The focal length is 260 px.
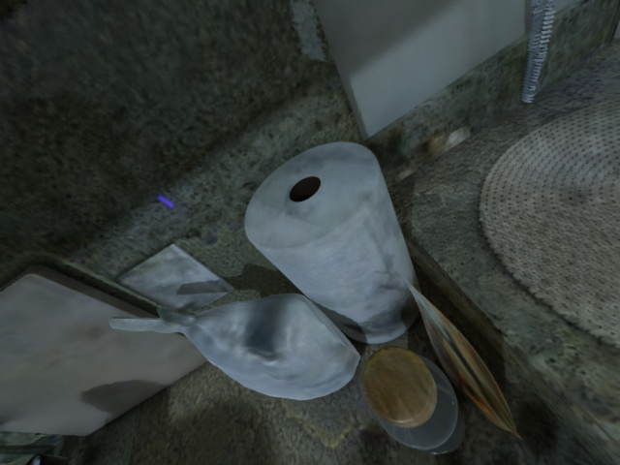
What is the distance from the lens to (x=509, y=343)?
0.265m

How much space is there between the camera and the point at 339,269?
0.263m

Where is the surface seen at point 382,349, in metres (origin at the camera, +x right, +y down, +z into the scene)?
(0.058, 0.094, 0.205)

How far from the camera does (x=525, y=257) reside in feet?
0.950

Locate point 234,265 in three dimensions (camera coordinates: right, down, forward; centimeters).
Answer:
(-13.3, 5.9, 45.3)

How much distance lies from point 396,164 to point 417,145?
4.3cm

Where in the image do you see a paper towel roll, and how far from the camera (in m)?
[327, 200], 0.258 m

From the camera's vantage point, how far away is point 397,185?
17.93 inches

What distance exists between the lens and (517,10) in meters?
0.368

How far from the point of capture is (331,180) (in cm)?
27.5

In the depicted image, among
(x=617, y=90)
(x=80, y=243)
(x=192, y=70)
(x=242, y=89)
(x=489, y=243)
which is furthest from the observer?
(x=617, y=90)

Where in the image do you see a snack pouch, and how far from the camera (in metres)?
(442, 338), 0.250 metres

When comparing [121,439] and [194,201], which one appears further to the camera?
[121,439]

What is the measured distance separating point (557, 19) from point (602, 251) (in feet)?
1.147

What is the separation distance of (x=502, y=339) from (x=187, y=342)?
20.06 inches

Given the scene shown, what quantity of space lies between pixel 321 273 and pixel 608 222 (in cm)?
31.4

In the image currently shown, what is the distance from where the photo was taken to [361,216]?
234 millimetres

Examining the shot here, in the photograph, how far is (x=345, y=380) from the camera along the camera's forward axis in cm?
38.3

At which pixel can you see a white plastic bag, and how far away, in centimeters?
(265, 332), 31.7 centimeters

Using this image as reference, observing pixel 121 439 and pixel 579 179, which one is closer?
pixel 579 179
